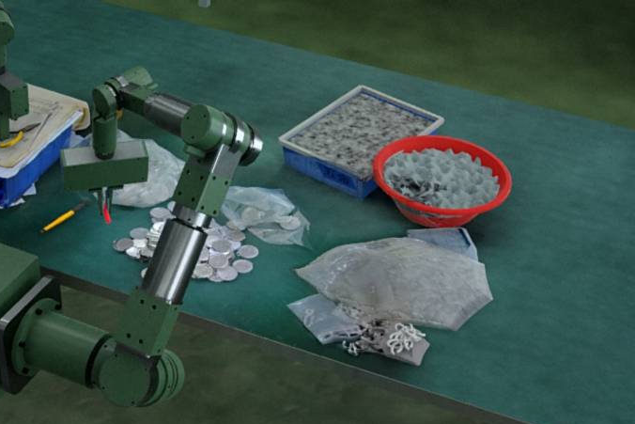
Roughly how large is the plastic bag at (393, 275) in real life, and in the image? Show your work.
True span ≈ 33.7 cm
Edges: (322, 253), (485, 305)
Span in pixels = √((485 − 322)² + (305 − 253)²) = 171 px
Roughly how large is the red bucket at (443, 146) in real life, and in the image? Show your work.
True span ≈ 29.0 cm
Edges: (375, 181), (510, 181)
Span in pixels = 510 − 375 = 135 px
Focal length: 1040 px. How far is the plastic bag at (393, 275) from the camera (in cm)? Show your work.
Depth = focal length × true span / span in pixels = 1040 × 33.7 / 171 = 205.0 cm
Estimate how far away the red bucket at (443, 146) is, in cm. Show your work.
Depth = focal length × true span / span in pixels = 1040 × 29.0 / 135 = 223.4 cm
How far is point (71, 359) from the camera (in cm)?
160.9
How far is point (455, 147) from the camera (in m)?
2.331
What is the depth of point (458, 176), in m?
2.244
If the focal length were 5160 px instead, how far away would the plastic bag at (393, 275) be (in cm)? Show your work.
Depth = focal length × true span / span in pixels = 5160 × 33.7 / 171 = 1016.9 cm
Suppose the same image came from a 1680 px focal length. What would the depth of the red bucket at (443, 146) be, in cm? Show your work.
Depth = focal length × true span / span in pixels = 1680 × 29.0 / 135 = 360.9 cm
